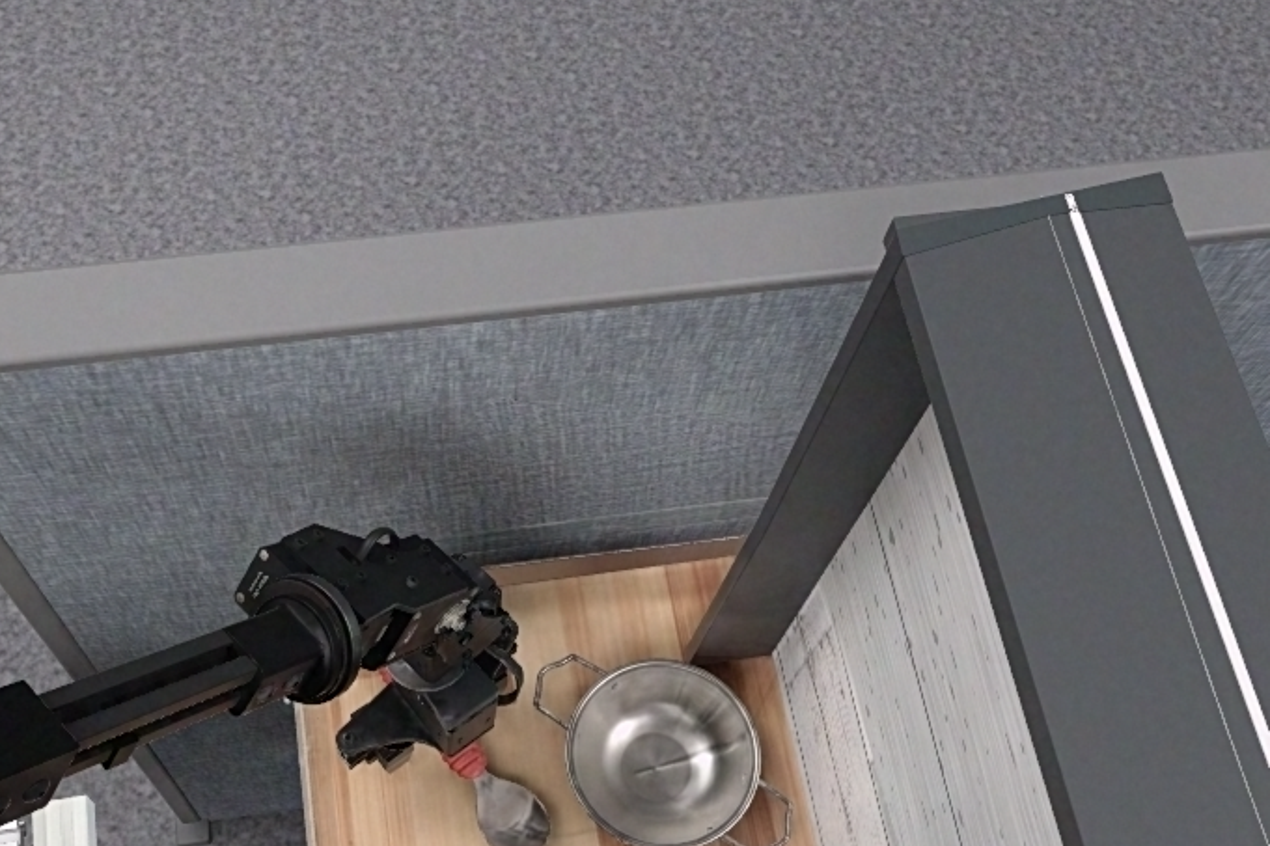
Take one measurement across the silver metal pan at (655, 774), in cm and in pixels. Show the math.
Actual span ~ 10.0 cm
Edges: (576, 799), (751, 715)
Apparent span = sqrt((751 - 576)**2 + (799 - 715)**2) = 194 px
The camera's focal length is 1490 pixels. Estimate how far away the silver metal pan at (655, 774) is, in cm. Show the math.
Depth = focal length * actual span / apparent span = 1490 * 10.0 / 194 = 76.8 cm
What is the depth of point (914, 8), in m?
1.80
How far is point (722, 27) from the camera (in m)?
1.76
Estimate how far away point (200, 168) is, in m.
1.64
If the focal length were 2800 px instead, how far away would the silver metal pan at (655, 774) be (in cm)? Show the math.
Depth = focal length * actual span / apparent span = 2800 * 10.0 / 194 = 144.3 cm
